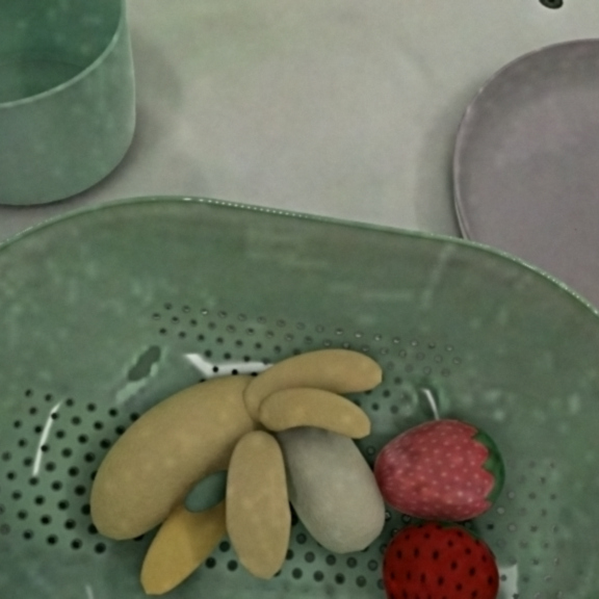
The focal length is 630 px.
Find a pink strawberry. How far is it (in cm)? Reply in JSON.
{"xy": [421, 463], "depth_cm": 25.3}
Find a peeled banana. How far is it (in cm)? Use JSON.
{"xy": [234, 427], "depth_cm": 25.3}
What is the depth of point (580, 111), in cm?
41.6
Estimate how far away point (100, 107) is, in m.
0.299
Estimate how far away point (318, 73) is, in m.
0.408
